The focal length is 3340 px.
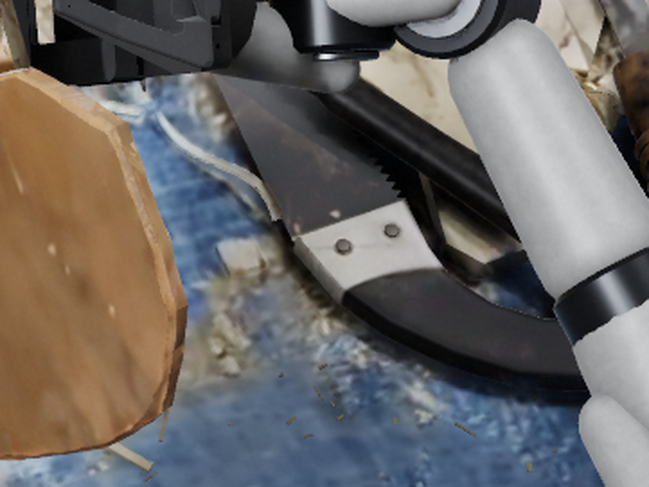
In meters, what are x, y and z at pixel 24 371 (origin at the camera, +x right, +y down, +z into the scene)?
(-0.129, 0.055, 1.437)

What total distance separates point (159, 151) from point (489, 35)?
0.50 m

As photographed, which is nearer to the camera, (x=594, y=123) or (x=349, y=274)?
(x=594, y=123)

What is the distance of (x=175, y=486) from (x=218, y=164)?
0.671 ft

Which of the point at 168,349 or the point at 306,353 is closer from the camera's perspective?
the point at 168,349

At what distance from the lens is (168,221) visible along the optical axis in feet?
6.47

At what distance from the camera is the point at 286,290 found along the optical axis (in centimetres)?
195.8

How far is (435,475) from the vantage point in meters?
1.91

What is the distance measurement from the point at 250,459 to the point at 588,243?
44.5 cm

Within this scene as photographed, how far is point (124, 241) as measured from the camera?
137.8 centimetres

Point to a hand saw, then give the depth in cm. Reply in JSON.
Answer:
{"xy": [471, 336], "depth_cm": 193.0}

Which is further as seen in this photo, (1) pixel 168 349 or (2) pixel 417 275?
(2) pixel 417 275

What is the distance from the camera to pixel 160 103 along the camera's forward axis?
200.9cm

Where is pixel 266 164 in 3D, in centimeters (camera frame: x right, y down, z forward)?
(-3.4, -4.7, 198.0)

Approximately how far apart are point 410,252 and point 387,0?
45.0 cm

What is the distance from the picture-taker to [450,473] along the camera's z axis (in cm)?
191.3

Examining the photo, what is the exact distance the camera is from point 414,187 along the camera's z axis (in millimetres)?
2000

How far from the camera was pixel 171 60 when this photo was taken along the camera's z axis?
1.43 metres
